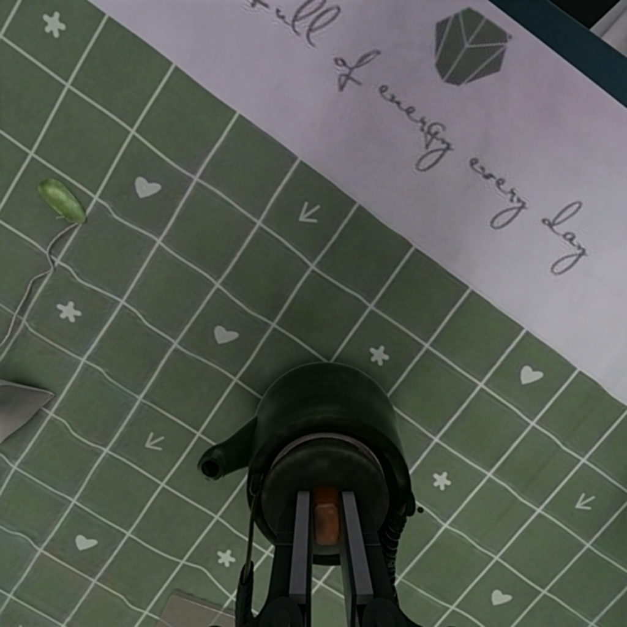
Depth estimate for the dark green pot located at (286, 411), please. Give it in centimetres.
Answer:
Its depth is about 12.3 cm.
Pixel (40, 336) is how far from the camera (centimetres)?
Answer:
The camera is 17.3 cm from pixel (40, 336).
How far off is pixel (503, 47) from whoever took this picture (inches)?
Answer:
6.0 in or so.
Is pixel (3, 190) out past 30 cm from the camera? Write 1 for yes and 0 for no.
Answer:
0
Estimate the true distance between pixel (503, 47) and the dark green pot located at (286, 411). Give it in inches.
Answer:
I get 9.8 in.
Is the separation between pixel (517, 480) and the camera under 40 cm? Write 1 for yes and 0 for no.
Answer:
1
